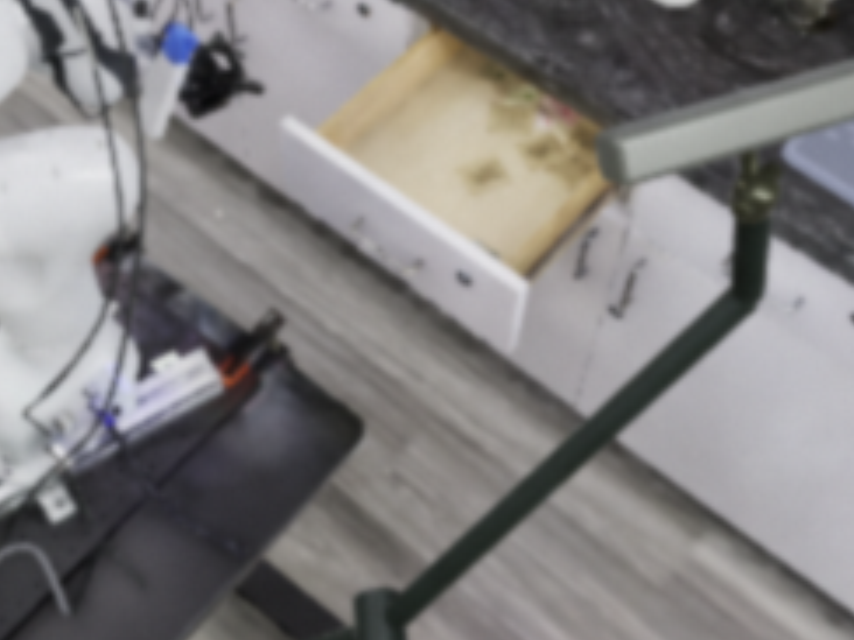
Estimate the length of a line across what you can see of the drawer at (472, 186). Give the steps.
Actual size ~ 35.2 cm
Edge pixels: (351, 98), (562, 251)
Size in pixels = sqrt((562 - 351)**2 + (251 - 98)**2) = 261 px
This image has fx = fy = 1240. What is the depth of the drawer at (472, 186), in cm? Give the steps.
Depth = focal length * actual size / size in pixels = 1240 * 35.2 / 261 = 167.2 cm
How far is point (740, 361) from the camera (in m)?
1.74
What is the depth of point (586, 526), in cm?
217.3
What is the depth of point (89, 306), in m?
1.27
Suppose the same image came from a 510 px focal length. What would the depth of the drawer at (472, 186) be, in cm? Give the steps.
Depth = focal length * actual size / size in pixels = 510 * 35.2 / 261 = 68.8 cm
